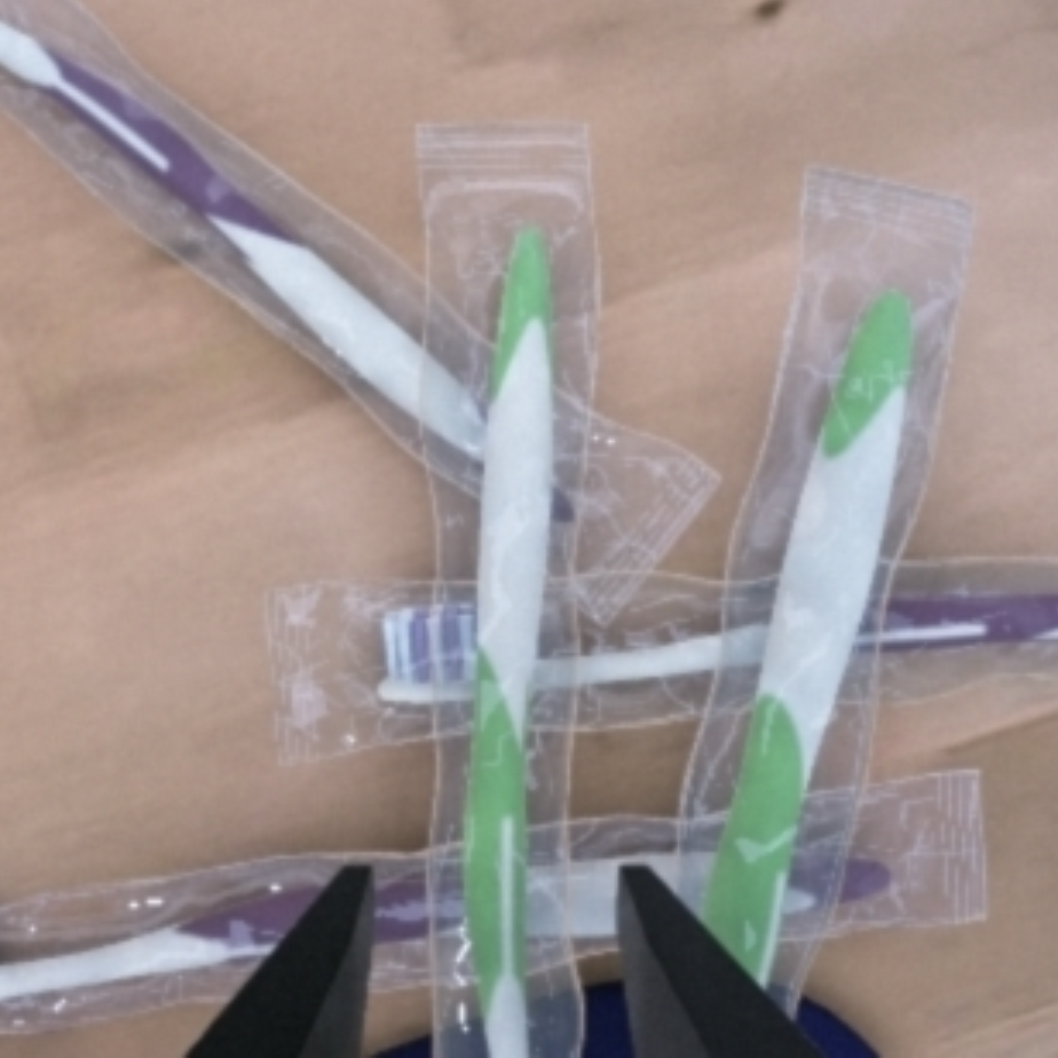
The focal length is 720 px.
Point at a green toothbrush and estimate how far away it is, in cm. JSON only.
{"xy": [510, 523], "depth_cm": 10.1}
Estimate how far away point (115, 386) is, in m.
0.129
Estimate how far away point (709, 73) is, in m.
0.128
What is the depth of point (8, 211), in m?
0.129
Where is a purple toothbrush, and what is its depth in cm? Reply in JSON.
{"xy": [231, 204], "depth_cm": 11.2}
